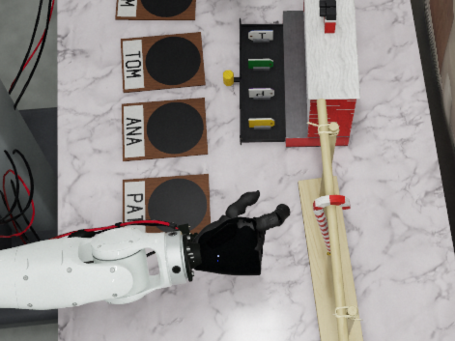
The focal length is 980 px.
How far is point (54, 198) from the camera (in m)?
2.316
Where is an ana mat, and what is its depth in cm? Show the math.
Position in the image: (186, 129)
Edge pixels: (121, 132), (206, 126)
Span in the image = sqrt((206 - 121)**2 + (132 - 126)**2) = 85 px
Real span ~ 15.7 cm
Distance from the camera = focal length * real span / span in the image = 980 * 15.7 / 85 = 181.0 cm
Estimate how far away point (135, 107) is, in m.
1.863
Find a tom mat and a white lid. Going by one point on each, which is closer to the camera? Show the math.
Tom mat: pixel (151, 66), depth ~ 190.3 cm
White lid: pixel (323, 15), depth ~ 165.1 cm
Depths: 165.1 < 190.3
Closer to the camera: white lid
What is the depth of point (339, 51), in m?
1.695
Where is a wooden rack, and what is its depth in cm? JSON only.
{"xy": [338, 281], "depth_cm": 138.7}
